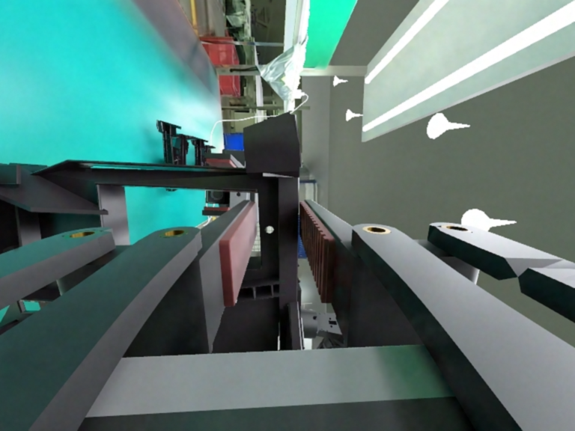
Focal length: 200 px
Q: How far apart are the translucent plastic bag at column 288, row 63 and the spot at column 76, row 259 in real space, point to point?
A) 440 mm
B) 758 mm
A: B) 758 mm
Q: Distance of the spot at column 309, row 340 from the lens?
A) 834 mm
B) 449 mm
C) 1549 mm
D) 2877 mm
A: C) 1549 mm
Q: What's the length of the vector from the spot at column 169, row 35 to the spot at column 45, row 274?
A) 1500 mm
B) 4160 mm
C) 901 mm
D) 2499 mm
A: C) 901 mm
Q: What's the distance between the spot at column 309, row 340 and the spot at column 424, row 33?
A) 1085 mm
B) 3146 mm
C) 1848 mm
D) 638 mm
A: C) 1848 mm
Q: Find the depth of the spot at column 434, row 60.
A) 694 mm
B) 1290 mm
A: A) 694 mm
